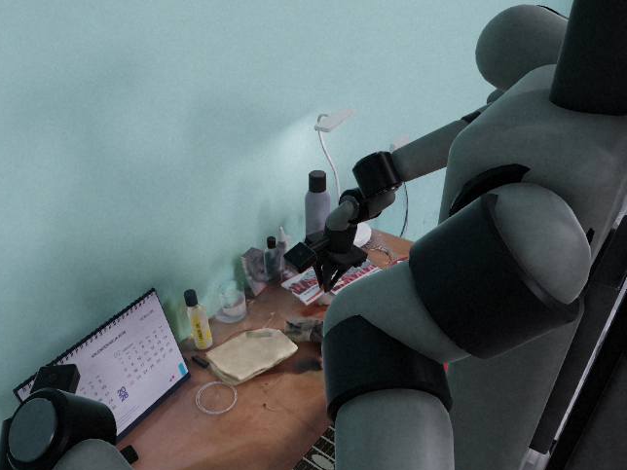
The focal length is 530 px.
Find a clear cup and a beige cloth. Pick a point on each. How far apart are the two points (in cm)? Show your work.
Clear cup: pixel (227, 293), depth ≈ 105.9 cm
Beige cloth: pixel (233, 368), depth ≈ 92.0 cm
Offset across the image ≈ 12.9 cm
Depth offset = 105.9 − 92.0 = 13.9 cm
Total distance = √(offset across the image² + depth offset²) = √(12.9² + 13.9²) = 19.0 cm
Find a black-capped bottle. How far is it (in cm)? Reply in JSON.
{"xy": [275, 274], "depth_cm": 109.1}
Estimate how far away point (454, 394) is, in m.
0.534
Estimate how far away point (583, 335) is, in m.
0.436
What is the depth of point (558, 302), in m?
0.308
